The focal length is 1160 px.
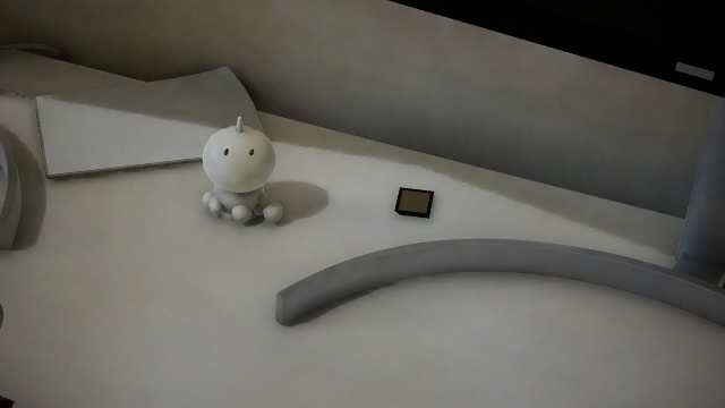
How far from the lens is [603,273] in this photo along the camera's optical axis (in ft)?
2.395

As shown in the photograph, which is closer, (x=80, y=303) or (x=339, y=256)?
(x=80, y=303)

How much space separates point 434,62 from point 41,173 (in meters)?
0.289

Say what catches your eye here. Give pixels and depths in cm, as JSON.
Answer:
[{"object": "flat white sheet", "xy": [79, 120], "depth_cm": 85.7}]

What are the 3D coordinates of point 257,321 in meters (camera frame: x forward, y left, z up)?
(0.689, 0.062, -0.070)

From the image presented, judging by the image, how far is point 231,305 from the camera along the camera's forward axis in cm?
70.0

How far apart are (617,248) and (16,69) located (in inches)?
19.37

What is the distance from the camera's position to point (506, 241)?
0.733 meters

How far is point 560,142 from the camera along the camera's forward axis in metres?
0.834

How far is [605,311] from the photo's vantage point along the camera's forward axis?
2.346 ft

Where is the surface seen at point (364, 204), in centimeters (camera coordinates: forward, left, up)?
(79.7, -0.1, 0.0)

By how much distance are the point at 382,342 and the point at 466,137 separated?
23.3cm

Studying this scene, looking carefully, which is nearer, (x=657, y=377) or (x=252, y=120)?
(x=657, y=377)

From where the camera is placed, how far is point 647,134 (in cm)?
80.5

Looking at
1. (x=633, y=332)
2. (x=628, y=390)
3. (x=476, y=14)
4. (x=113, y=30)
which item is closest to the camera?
(x=476, y=14)

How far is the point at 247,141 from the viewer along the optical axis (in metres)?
0.744

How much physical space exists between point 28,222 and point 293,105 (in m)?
0.237

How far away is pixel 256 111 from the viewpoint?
34.90 inches
